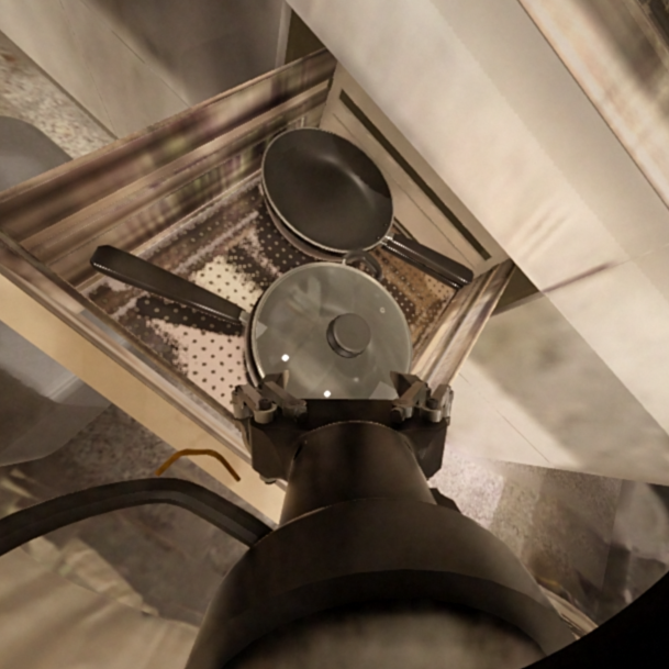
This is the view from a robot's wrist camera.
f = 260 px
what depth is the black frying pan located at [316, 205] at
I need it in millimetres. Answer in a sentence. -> The depth of the black frying pan located at [316, 205] is 460 mm.
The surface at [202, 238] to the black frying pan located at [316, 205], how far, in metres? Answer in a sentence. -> A straight line from the surface at [202, 238] to the black frying pan located at [316, 205] would be 0.184 m long.
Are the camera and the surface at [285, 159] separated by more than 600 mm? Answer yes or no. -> no
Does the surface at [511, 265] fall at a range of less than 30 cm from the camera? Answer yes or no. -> no
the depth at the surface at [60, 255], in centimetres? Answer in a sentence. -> The distance between the lens and the surface at [60, 255] is 28.5 cm.
